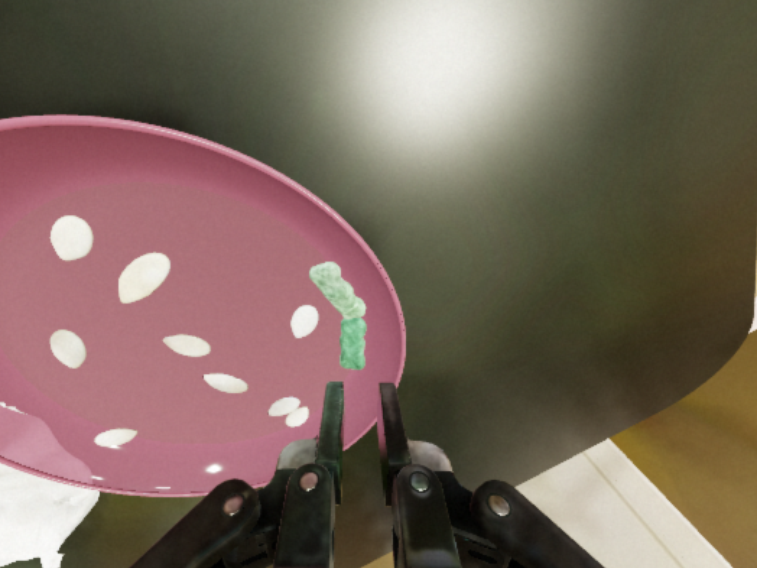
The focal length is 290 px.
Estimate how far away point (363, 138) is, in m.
0.100
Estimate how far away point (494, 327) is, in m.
0.162
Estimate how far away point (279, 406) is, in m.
0.159
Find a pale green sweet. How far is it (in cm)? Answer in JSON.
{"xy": [341, 289], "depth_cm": 11.8}
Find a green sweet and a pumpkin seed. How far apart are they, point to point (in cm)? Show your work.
Green sweet: at (354, 337), depth ≈ 13.4 cm
Pumpkin seed: at (70, 344), depth ≈ 11.8 cm
Gap in the image plane ≈ 11.5 cm
Depth gap = 13.4 − 11.8 = 1.6 cm
Straight-line distance = √(gap in the image plane² + depth gap²) = √(11.5² + 1.6²) = 11.6 cm
